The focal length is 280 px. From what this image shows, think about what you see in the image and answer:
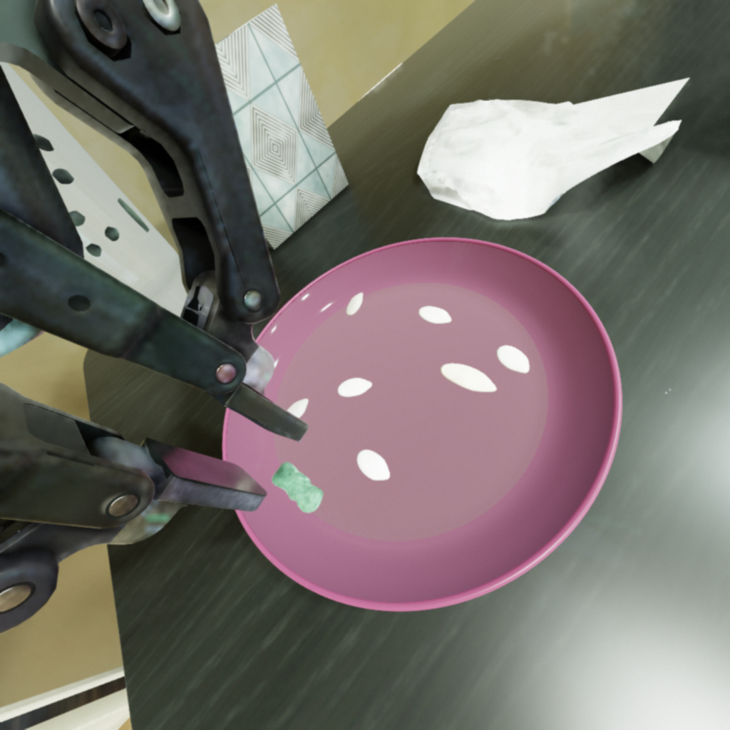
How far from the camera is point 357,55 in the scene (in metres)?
0.420

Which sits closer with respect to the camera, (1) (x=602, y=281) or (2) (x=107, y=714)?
(1) (x=602, y=281)

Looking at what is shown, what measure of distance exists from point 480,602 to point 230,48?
1.152 ft

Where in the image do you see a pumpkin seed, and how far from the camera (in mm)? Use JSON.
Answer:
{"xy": [381, 472], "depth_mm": 125}

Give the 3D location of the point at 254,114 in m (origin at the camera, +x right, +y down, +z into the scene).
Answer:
(-0.089, -0.202, 0.222)

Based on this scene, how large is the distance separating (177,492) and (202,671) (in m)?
0.109

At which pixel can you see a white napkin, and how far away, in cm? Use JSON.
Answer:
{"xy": [503, 176], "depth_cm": 20.2}

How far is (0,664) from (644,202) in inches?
41.34

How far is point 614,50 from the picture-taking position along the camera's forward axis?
247mm

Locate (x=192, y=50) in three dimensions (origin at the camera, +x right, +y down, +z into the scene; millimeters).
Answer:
(-29, -53, 46)

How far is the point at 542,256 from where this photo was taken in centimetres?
16.0

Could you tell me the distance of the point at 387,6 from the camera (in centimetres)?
41.7

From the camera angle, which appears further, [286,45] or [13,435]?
[286,45]

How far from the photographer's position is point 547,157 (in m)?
0.186

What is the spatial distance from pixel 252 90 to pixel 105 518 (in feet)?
0.963

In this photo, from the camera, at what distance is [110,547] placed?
166 mm

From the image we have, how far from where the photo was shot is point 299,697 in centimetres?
10.0

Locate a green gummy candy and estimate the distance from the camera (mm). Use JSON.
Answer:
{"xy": [303, 485], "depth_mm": 131}

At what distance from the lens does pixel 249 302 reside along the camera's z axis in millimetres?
67

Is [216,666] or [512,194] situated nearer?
[216,666]
